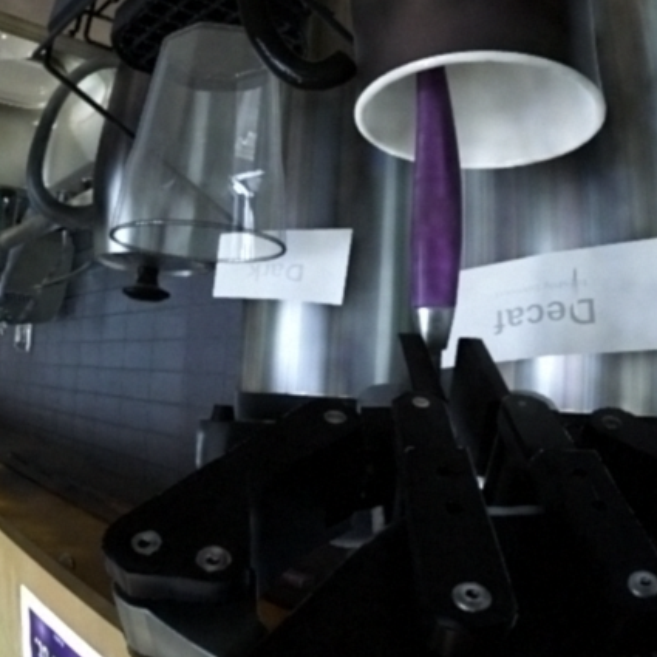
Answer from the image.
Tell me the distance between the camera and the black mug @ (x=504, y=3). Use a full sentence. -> In this image, the depth of the black mug @ (x=504, y=3) is roughly 0.148 m.
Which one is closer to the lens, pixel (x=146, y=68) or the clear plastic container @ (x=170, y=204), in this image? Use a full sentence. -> Measured from the camera, the closer of pixel (x=146, y=68) and the clear plastic container @ (x=170, y=204) is the clear plastic container @ (x=170, y=204).
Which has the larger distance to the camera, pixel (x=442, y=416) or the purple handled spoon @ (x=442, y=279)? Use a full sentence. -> As for pixel (x=442, y=416) and the purple handled spoon @ (x=442, y=279), the farther away is the purple handled spoon @ (x=442, y=279).
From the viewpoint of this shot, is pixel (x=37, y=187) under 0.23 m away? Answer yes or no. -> No
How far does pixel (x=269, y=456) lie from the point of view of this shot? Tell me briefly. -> The distance between the lens and pixel (x=269, y=456) is 0.106 m.
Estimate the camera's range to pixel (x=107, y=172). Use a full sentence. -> From where the picture was taken, pixel (x=107, y=172) is about 0.420 m away.
